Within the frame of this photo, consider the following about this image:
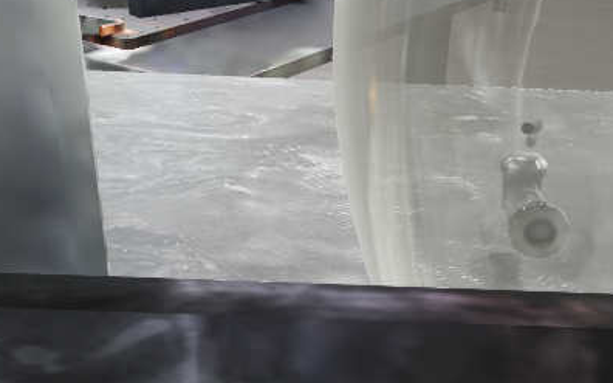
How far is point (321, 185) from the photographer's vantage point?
763mm

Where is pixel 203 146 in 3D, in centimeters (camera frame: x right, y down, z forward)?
(-7.7, -3.4, 82.4)

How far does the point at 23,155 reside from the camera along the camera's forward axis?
0.452m

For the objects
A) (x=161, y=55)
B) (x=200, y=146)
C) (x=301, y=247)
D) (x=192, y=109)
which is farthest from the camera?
(x=161, y=55)

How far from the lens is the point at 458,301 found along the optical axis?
0.395 meters

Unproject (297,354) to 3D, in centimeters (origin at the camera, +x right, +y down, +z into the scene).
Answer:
(-0.3, 6.2, 41.8)

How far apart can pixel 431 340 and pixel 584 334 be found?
58mm

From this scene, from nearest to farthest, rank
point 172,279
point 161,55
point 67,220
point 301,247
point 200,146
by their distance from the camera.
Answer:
point 172,279 → point 67,220 → point 301,247 → point 200,146 → point 161,55

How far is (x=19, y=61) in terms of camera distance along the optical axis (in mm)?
421

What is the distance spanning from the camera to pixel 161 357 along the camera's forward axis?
0.419 metres

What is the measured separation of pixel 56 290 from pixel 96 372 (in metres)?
0.046

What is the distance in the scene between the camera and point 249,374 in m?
0.421

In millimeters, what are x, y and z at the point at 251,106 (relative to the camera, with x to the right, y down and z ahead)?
(-46, -71, 917)

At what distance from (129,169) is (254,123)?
0.137 m

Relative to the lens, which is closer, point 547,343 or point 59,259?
point 547,343

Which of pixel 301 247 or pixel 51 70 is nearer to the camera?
pixel 51 70

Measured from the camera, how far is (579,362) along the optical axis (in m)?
0.418

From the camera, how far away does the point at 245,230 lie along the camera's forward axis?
689 mm

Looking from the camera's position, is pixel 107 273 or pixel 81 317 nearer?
pixel 81 317

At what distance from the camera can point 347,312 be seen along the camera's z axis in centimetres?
38.4

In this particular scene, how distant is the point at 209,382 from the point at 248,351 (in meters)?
0.020

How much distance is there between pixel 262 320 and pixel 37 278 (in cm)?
8.3

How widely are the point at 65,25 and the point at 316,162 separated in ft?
1.335
